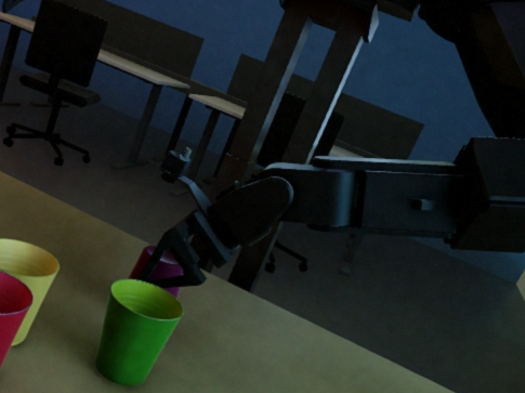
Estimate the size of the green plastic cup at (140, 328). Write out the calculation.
Physical size ≈ 10.5 cm
Endpoints: (128, 385), (150, 283)
Size in pixels = √((150 - 128)² + (385 - 283)²) = 104 px
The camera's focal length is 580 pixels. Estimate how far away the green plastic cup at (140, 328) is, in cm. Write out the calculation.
Distance from the camera = focal length × physical size / size in pixels = 580 × 10.5 / 104 = 58.6 cm
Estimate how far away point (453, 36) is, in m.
0.815
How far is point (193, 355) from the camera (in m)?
0.678
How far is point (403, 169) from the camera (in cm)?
60.2
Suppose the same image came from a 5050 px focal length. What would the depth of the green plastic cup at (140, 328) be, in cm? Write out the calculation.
Distance from the camera = focal length × physical size / size in pixels = 5050 × 10.5 / 104 = 509.9 cm
